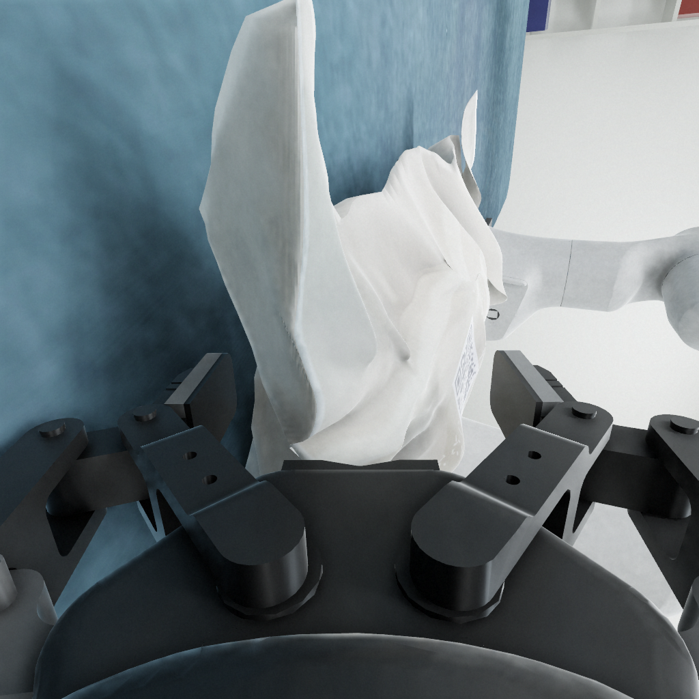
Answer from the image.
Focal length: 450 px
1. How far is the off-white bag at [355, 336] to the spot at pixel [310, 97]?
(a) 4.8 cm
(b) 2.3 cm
a
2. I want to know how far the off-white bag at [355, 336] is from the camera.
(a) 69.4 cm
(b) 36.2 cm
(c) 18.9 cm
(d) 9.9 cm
d
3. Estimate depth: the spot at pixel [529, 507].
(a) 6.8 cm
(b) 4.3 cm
a
